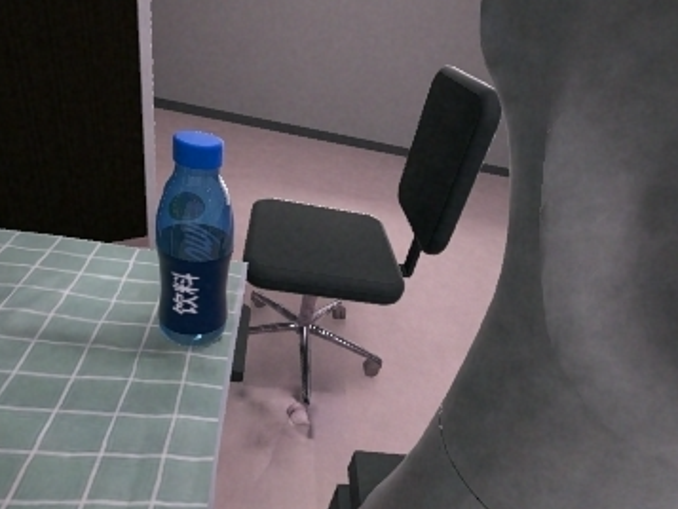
Where along the depth axis is the office chair @ column 449, row 118, counting from the camera (centimeters)? Leave out the unit.
113.9
Need to know the nearer one: the blue plastic bottle @ column 181, row 251 or the surface at column 33, row 150.
blue plastic bottle @ column 181, row 251
What's the range from the camera to the surface at column 107, row 443 (centimeters)? Leave out the unit.
32.4
